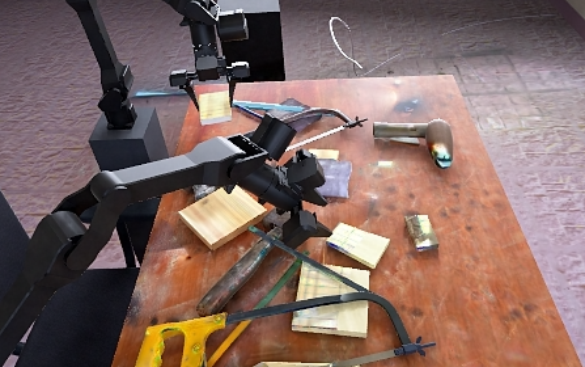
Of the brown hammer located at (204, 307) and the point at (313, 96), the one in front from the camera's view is the brown hammer located at (204, 307).
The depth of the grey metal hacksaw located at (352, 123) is 4.0 feet.
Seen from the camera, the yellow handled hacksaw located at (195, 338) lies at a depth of 2.6 feet.
